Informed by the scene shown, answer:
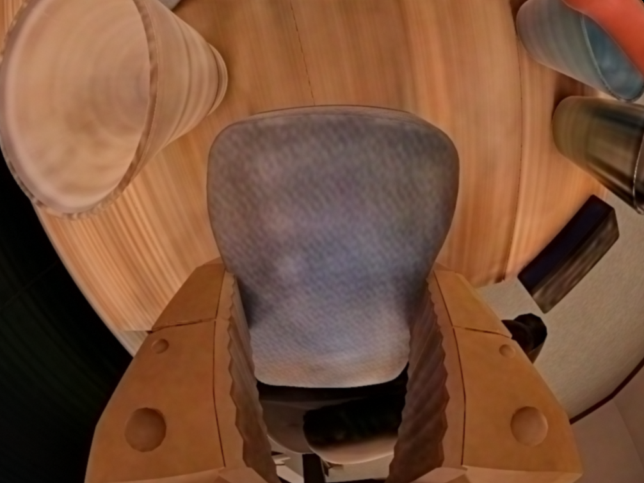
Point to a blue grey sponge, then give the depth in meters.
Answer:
(325,181), 0.072 meters

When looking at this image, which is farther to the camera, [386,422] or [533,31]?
[386,422]

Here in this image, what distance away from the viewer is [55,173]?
0.263ft

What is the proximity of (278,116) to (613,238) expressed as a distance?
1.048 ft

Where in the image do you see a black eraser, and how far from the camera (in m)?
(550,276), 0.191 m

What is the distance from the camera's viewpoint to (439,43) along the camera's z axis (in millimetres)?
131

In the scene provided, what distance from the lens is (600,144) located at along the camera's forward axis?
101 mm

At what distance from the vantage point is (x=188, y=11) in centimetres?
11.7

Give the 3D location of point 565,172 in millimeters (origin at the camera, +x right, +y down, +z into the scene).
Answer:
(211, -60, 170)

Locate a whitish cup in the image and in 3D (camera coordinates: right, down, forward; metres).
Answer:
(83, 102), at (-0.126, -0.074, 0.096)

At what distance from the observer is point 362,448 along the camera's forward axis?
317mm

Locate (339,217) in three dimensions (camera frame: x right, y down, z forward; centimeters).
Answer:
(0.5, -0.7, 7.8)

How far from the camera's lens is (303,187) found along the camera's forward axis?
73 millimetres

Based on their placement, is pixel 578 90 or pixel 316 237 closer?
pixel 316 237

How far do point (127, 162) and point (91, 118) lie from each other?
0.05m

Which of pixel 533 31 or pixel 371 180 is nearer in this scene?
pixel 371 180

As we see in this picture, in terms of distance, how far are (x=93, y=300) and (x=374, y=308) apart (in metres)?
0.33

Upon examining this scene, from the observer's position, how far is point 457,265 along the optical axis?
219 mm

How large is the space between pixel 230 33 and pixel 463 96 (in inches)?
5.99

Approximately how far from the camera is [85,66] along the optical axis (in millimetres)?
85
